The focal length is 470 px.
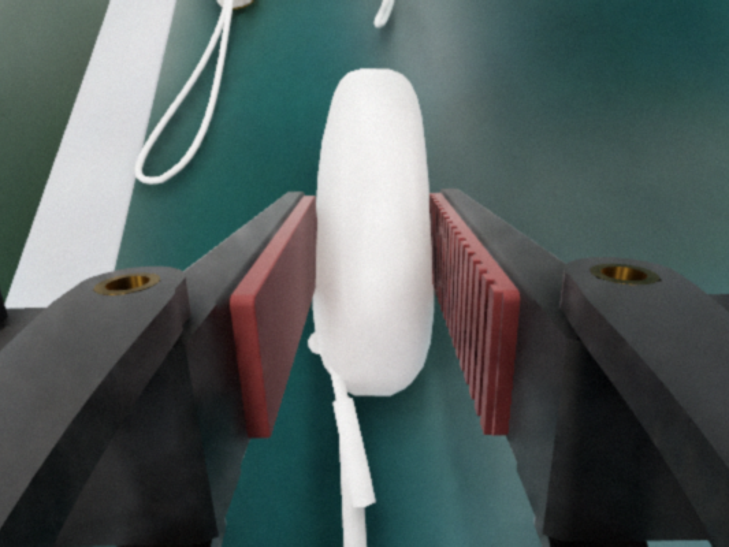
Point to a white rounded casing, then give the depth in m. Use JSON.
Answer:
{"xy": [374, 204], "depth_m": 0.103}

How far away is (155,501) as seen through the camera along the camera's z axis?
0.160 ft

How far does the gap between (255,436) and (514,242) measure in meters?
0.05

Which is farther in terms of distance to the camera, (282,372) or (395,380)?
(395,380)

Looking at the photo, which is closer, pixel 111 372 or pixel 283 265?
pixel 111 372

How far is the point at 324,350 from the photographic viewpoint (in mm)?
112

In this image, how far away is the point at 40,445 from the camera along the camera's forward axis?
24mm

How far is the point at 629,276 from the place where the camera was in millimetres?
47

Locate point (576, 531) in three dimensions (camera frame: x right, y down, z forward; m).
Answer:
(0.022, 0.027, 0.049)

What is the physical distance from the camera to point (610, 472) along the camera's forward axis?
47mm

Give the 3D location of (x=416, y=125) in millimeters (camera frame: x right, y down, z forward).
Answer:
(13, -37, 117)

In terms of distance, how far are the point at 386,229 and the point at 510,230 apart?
29 millimetres

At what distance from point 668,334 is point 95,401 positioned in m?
0.04

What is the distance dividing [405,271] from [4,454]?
0.08 meters

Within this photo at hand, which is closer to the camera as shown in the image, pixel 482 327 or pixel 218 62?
pixel 482 327

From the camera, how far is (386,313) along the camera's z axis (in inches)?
3.90

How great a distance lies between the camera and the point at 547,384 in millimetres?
48

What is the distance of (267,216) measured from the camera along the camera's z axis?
3.76 inches
